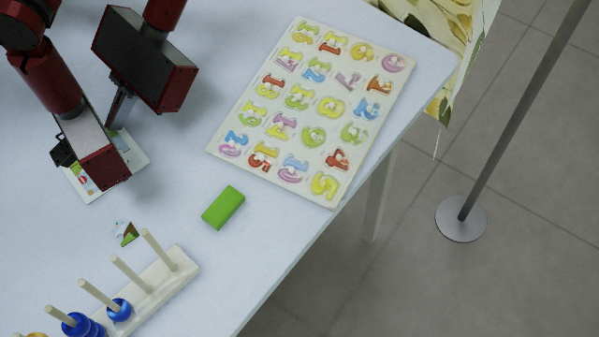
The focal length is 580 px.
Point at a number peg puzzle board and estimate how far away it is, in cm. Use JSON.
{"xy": [311, 154], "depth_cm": 83.2}
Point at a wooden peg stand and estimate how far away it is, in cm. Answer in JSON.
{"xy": [152, 292], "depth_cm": 73.7}
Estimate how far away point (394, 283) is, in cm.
149.9
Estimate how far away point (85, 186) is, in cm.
82.4
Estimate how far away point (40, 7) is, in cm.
55.8
